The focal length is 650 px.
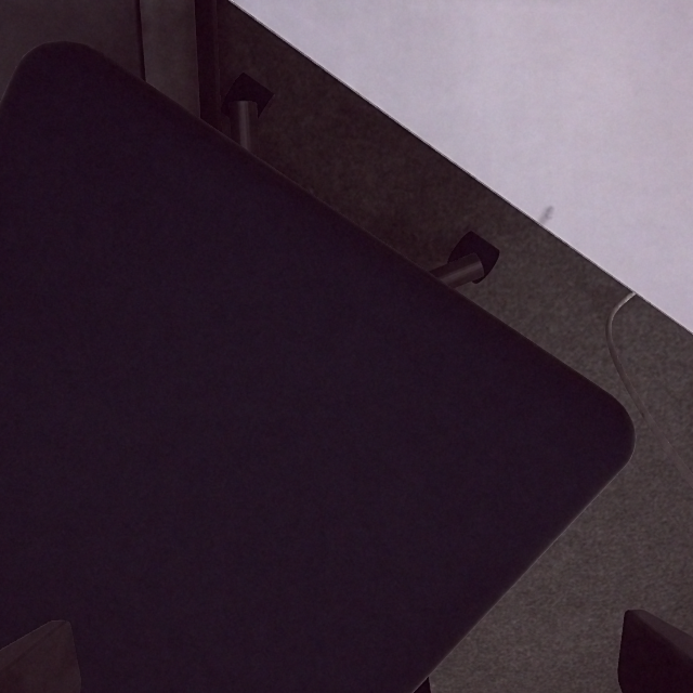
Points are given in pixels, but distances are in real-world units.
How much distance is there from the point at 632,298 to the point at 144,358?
0.698 metres

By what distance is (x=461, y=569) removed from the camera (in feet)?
1.629

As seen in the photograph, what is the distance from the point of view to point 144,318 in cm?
42.9

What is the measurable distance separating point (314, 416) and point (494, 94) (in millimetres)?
306

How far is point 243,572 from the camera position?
0.499m

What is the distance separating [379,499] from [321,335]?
0.134 m

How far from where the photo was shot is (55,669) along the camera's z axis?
0.328 ft

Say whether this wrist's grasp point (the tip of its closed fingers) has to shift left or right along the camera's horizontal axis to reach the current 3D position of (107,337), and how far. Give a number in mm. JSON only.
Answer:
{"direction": "left", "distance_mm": 159}

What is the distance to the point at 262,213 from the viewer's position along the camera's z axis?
1.337 feet

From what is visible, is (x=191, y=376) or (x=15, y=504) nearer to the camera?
(x=191, y=376)

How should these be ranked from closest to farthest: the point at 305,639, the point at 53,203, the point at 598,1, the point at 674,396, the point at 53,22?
1. the point at 598,1
2. the point at 53,203
3. the point at 305,639
4. the point at 53,22
5. the point at 674,396

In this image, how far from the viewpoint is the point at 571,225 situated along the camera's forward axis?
18.9 centimetres

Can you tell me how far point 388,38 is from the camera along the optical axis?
0.172 meters

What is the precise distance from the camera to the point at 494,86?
0.176 metres

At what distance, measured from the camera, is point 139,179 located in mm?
398

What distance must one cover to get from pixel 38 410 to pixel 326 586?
24.9 cm

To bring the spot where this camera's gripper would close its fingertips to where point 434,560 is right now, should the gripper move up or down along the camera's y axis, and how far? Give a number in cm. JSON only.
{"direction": "down", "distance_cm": 11.3}

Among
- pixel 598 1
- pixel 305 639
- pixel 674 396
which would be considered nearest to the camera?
pixel 598 1

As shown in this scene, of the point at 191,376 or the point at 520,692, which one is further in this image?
the point at 520,692

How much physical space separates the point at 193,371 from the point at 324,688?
29.6 cm

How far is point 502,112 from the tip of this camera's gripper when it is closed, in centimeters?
14.1

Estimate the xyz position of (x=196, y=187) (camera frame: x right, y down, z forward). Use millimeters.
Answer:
(-92, -98, 400)

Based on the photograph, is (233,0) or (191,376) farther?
(191,376)

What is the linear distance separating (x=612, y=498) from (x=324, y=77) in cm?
74.0

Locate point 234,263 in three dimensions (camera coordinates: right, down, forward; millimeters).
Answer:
(-72, -53, 416)

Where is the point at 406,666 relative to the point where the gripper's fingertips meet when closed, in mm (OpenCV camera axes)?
(49, 211, 423)

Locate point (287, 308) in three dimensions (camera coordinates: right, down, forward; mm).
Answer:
(-39, -25, 426)
